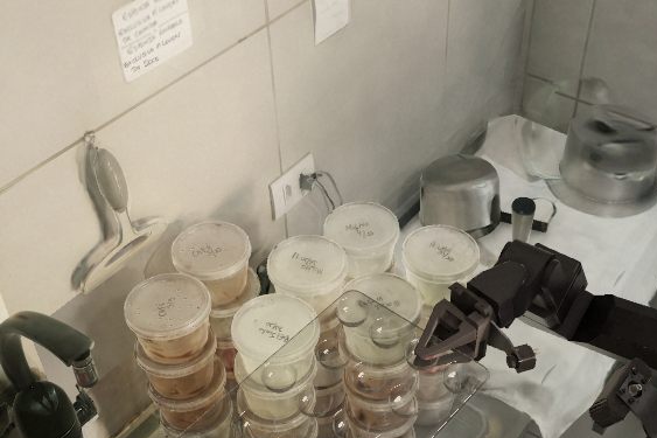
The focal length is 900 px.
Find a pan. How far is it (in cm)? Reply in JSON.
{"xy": [617, 138], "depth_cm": 200.4}
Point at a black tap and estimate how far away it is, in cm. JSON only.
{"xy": [56, 428], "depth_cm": 119.1}
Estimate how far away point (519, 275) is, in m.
1.20
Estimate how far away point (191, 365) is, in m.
1.29
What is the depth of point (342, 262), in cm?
134.0
